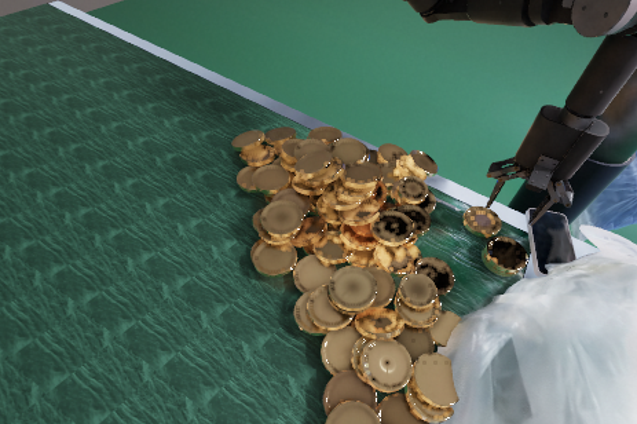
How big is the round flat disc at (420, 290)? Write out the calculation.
Actual span ≈ 6.1 cm
Edge pixels: (399, 290), (437, 290)
Span in pixels = 437 − 399 = 38 px
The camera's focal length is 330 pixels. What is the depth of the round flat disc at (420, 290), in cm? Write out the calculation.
Distance from the camera = focal length × actual span ÷ span in pixels = 330 × 6.1 ÷ 38 = 53.0 cm
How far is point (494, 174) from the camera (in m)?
0.552
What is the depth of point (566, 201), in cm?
52.7
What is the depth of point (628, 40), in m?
0.354
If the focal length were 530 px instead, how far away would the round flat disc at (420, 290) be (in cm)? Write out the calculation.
Distance from the camera = focal length × actual span ÷ span in pixels = 530 × 6.1 ÷ 38 = 85.1 cm
